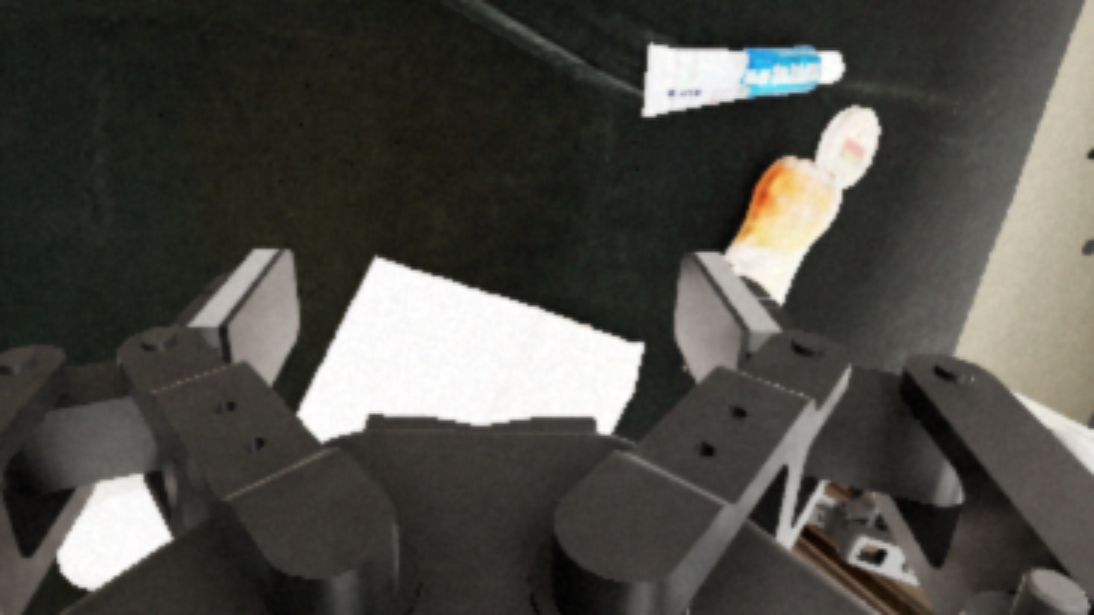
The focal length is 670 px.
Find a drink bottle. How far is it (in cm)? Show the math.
Pixel: (810, 199)
Edges: (750, 204), (811, 241)
Apparent span = √((811 − 750)² + (241 − 204)²) = 71 px
Real span ≈ 5.8 cm
Distance from the camera = focal length × real span ÷ apparent span = 670 × 5.8 ÷ 71 = 54.7 cm
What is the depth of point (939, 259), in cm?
87.2
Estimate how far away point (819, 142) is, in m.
0.641
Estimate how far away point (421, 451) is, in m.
0.083
